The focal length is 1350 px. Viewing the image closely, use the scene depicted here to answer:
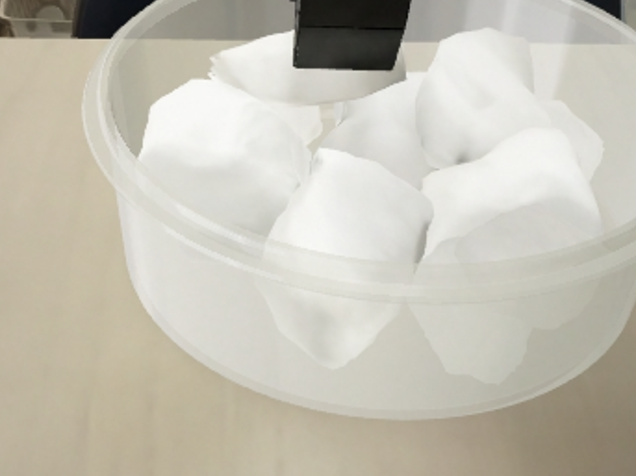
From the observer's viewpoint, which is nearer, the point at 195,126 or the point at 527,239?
the point at 527,239

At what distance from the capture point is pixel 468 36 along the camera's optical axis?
0.364m

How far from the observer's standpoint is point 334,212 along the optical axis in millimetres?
310

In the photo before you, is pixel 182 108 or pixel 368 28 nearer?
pixel 368 28

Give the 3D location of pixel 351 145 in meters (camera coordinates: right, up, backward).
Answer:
(0.009, 0.024, -0.354)

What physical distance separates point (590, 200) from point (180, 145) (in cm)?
10.3

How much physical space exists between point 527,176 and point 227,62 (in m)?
0.090

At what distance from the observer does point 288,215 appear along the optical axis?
1.005 ft

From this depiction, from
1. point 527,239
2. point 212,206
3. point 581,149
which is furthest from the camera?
point 581,149

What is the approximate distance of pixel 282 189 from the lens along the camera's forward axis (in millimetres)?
340

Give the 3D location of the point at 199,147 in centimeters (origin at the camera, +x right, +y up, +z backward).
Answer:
(-3.1, 2.4, -34.8)

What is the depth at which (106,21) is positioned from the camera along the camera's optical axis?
3.392 ft

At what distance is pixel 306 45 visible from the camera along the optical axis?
0.336 metres

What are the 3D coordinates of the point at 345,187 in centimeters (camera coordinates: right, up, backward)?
(0.7, 1.2, -31.9)

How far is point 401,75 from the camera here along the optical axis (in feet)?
1.187

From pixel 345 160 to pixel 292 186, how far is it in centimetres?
2.2

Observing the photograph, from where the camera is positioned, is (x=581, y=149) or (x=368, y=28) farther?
(x=581, y=149)

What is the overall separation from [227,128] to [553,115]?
0.092m

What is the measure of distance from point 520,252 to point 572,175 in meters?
0.034

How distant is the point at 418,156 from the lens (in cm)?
35.9

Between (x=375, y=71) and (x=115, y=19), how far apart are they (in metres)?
0.707

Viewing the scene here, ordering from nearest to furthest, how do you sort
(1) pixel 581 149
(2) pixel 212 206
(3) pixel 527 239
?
1. (3) pixel 527 239
2. (2) pixel 212 206
3. (1) pixel 581 149

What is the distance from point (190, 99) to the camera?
355 millimetres
